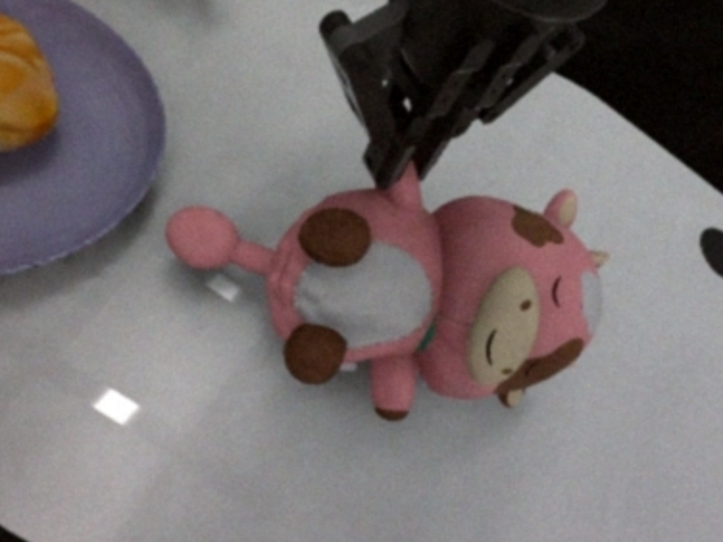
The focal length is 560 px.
Question: Any idea how far the spot at pixel <556, 37> is from the pink doll at pixel <462, 302> in inches? Leave out the unit.
Answer: 5.2

Question: Depth estimate for the pink doll at pixel <462, 302>, please. (Unit: inches) Leave out the unit.
Answer: 11.1

Question: Quick one: depth of the spot at pixel <495, 246> in inches? Leave out the unit.
Answer: 11.1

Question: What's the depth to the spot at pixel <537, 206> in inches? Leave out the unit.
Answer: 18.6

Question: Distance of the spot at pixel <514, 98> relative to the spot at pixel <316, 250> in inches? Leave out the unit.
Answer: 4.8

Question: Estimate how far the spot at pixel <537, 206> lies from the spot at pixel <266, 118> in the physical scene. (Unit: inches) Leave out the unit.
Answer: 9.2

